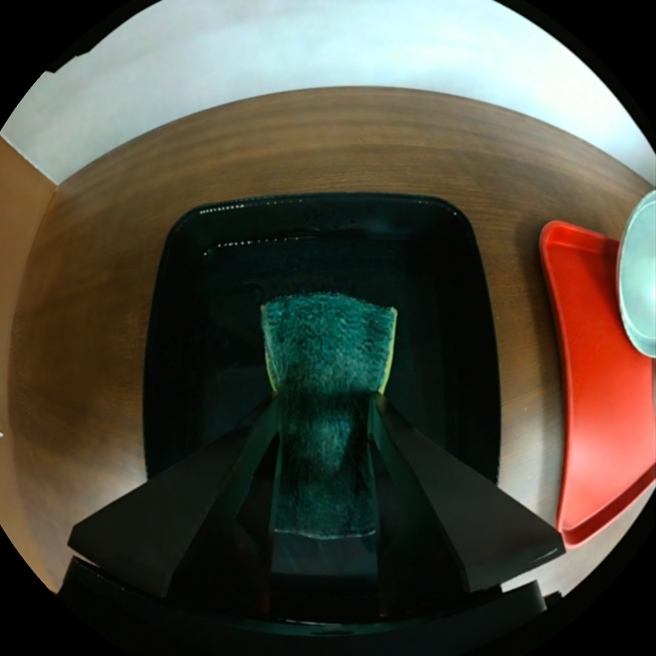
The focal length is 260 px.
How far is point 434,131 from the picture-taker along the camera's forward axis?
0.212 meters

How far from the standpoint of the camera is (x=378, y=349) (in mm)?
91

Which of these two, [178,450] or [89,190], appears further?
[89,190]

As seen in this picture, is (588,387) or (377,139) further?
(377,139)

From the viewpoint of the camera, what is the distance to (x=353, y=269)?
16.2cm

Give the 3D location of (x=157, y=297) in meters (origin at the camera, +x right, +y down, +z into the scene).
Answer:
(-0.096, -0.017, 0.127)

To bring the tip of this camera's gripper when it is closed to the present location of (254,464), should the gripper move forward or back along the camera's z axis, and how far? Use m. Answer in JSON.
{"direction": "back", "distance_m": 0.038}

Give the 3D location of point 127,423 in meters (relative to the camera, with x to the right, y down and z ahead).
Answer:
(-0.154, 0.073, 0.152)

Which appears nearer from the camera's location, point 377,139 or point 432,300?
point 432,300

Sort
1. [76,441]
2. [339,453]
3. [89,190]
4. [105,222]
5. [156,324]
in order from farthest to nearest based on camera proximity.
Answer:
[89,190] > [105,222] > [76,441] > [156,324] > [339,453]

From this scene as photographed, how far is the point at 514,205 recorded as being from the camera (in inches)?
7.39

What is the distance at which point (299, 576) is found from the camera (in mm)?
116

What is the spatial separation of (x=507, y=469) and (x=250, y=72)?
0.471 meters

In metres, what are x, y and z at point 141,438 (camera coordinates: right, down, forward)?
(-0.138, 0.082, 0.149)

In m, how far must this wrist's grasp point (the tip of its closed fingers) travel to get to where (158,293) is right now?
0.112

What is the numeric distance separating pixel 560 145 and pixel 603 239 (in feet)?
0.695

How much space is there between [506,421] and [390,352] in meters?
0.124

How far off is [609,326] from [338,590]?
1.073 ft

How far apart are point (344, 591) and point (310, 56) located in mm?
504

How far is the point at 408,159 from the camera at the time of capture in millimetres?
200

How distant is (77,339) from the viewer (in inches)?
6.66

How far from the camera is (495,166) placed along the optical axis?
0.201m

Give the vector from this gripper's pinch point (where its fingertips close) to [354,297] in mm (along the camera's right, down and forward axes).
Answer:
(17, -48, 62)

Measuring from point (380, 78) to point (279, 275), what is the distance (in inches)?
12.32

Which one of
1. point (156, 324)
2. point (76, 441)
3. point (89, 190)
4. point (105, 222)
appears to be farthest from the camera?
point (89, 190)

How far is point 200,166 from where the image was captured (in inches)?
8.16

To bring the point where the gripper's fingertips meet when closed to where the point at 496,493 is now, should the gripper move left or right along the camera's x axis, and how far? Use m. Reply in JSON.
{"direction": "right", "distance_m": 0.031}
